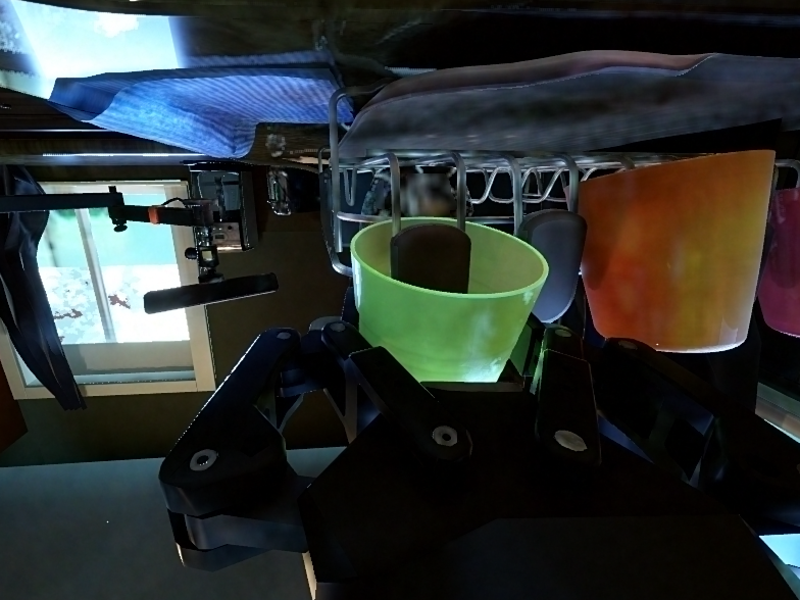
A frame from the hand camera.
To get the tool pointing straight at the blue striped cloth @ (167, 113), which way do I go and by how much?
Answer:
left: 17.5 cm, up: 9.9 cm
What's the remaining forward stroke to the blue striped cloth @ (167, 113)?
Answer:
10.5 cm
